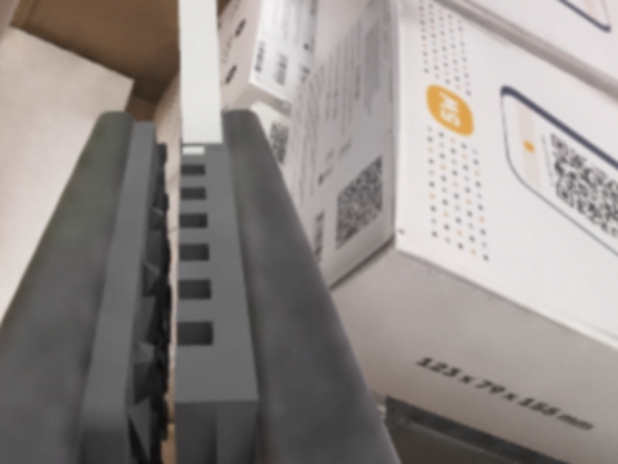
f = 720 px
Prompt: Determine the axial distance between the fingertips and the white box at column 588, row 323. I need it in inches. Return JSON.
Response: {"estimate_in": 4.0}

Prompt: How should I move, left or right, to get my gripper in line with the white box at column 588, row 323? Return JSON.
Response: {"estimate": "right"}

